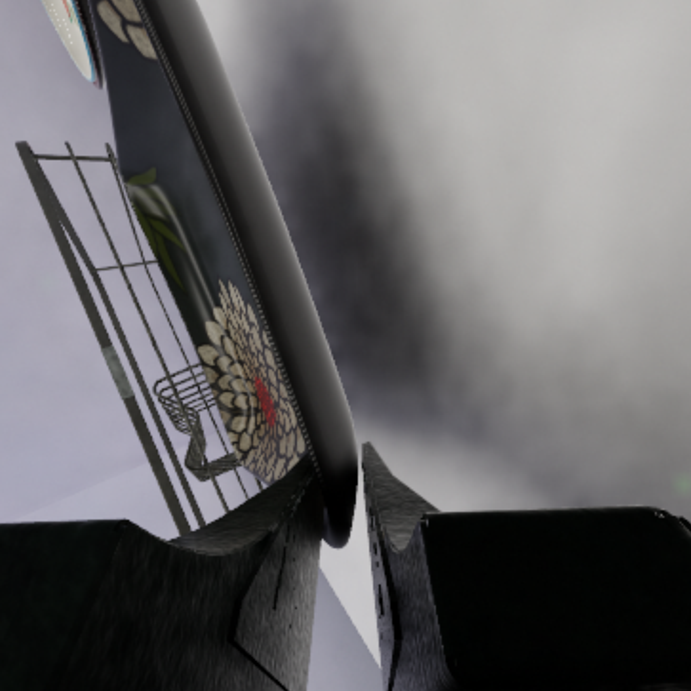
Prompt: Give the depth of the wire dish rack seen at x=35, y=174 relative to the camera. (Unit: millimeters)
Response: 364

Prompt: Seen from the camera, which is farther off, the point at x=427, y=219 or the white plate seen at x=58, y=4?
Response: white plate seen at x=58, y=4

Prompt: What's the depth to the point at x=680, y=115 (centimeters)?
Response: 6.7

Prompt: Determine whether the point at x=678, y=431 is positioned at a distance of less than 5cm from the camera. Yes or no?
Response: no

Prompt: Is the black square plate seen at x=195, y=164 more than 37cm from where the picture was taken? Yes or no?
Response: no

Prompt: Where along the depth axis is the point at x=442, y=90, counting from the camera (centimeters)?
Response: 10.8

